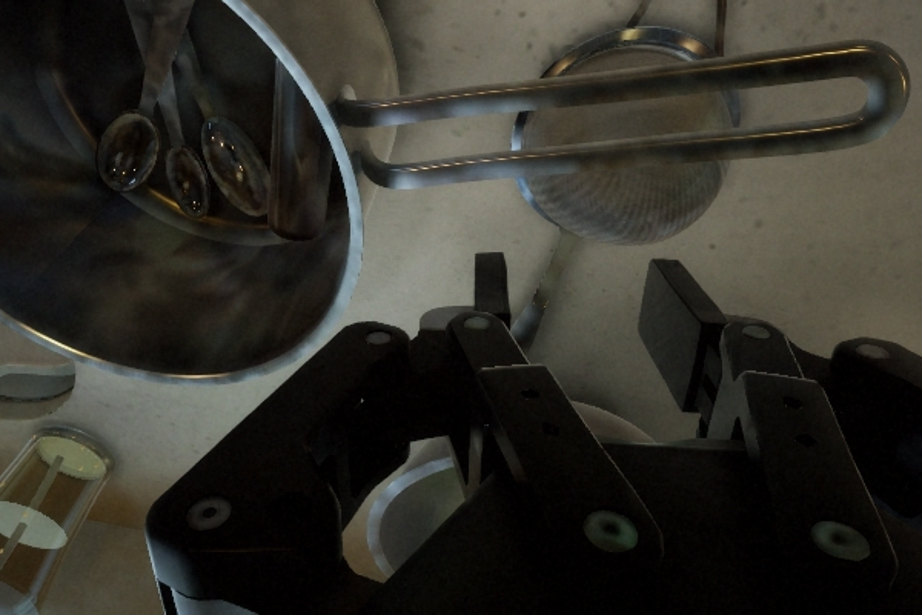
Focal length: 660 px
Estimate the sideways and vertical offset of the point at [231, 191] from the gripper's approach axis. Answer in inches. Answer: Left by 5.3 inches, down by 0.7 inches.
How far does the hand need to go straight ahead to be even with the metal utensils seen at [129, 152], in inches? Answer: ~5.7 inches.
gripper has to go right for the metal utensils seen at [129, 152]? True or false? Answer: False.
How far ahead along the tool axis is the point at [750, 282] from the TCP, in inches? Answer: ~5.6 inches.
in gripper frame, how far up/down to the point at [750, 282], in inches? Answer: Down by 2.5 inches.
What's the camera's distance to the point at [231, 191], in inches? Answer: ~12.0 inches.
